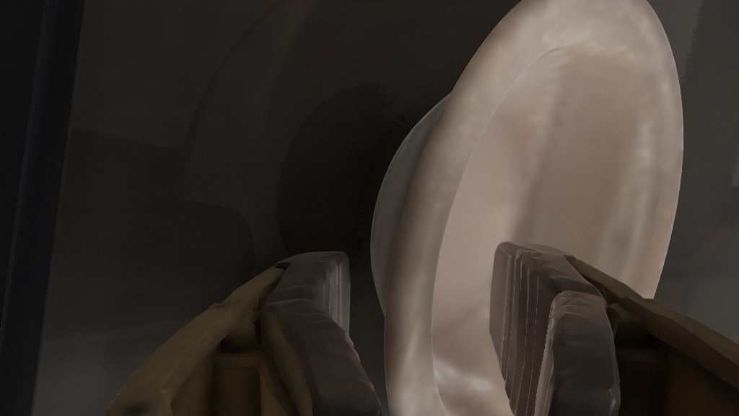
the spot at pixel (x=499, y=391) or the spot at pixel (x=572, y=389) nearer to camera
It looks like the spot at pixel (x=572, y=389) is nearer.
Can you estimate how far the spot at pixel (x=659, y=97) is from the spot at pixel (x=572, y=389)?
Somewhere around 163 mm.
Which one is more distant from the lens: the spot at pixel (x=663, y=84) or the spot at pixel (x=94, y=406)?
The spot at pixel (x=663, y=84).
